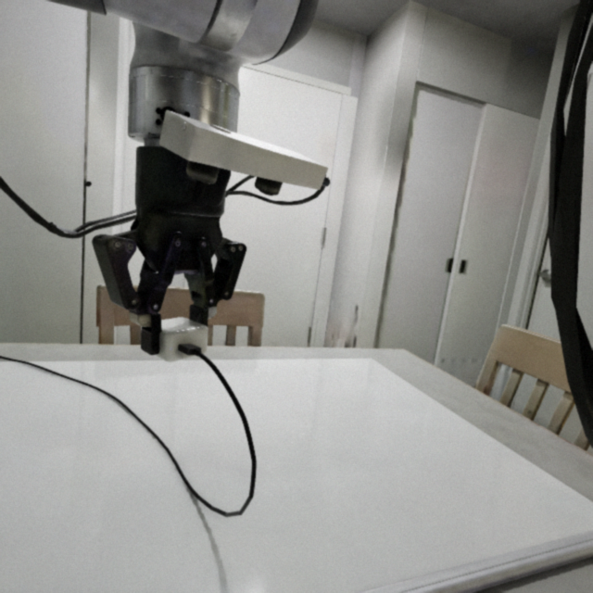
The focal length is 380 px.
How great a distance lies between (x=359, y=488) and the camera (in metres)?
0.466

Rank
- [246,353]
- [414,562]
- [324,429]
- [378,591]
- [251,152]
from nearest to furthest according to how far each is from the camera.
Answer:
[251,152] → [378,591] → [414,562] → [324,429] → [246,353]

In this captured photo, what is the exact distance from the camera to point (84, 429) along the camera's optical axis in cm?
52.3

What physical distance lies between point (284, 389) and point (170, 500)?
13.72 inches

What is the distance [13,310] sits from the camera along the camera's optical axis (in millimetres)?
1859

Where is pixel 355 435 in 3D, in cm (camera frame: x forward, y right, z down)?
(59.6, 9.3, 22.0)

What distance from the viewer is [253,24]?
0.222m

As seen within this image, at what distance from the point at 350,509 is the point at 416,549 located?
0.078 meters

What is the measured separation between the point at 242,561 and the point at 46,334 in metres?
2.007

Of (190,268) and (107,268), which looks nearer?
(107,268)

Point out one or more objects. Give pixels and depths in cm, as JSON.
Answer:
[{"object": "black charging cable", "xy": [243, 420], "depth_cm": 29.6}, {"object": "phone charger", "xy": [176, 334], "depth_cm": 32.7}]

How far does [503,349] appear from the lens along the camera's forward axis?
3.173ft

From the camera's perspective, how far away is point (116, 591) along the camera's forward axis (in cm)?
30.2

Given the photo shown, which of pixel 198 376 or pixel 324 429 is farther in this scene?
pixel 198 376

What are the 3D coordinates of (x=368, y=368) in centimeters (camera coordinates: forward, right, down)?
(91.5, 17.5, 17.5)

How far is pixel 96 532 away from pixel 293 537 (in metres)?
0.188

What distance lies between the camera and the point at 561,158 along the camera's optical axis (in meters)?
0.147

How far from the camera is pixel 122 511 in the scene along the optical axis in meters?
0.385
